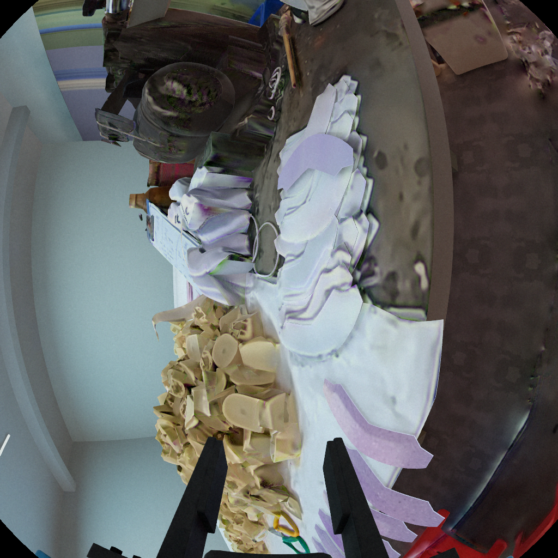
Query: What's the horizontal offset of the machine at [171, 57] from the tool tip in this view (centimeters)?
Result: left: 14.8 centimeters
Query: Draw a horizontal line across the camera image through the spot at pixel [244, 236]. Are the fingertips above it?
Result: no
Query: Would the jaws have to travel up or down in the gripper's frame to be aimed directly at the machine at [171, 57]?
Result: up
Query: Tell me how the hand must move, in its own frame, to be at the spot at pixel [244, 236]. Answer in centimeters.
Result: left: 4.3 centimeters, up: 9.9 centimeters, forward: 24.8 centimeters
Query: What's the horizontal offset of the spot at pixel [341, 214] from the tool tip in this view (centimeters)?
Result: right: 4.9 centimeters
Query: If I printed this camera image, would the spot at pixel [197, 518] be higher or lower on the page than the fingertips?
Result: lower
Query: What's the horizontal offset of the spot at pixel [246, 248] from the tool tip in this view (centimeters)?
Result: left: 4.1 centimeters
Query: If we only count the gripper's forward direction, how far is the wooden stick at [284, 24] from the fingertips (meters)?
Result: 0.188 meters
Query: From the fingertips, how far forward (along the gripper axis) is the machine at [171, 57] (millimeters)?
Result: 200 millimeters
